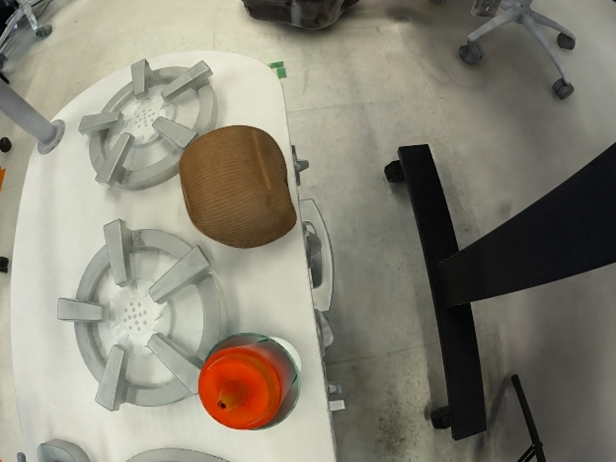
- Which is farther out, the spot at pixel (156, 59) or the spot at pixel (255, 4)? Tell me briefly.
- The spot at pixel (255, 4) is deeper.
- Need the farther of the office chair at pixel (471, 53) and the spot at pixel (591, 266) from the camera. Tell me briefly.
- The office chair at pixel (471, 53).
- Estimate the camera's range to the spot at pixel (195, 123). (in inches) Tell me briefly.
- Maybe 9.6 inches.
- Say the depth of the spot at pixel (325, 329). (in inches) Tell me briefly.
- About 9.8 inches from the camera.
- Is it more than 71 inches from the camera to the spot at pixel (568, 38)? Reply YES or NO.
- NO
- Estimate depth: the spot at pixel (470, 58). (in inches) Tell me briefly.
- I'd say 31.1 inches.
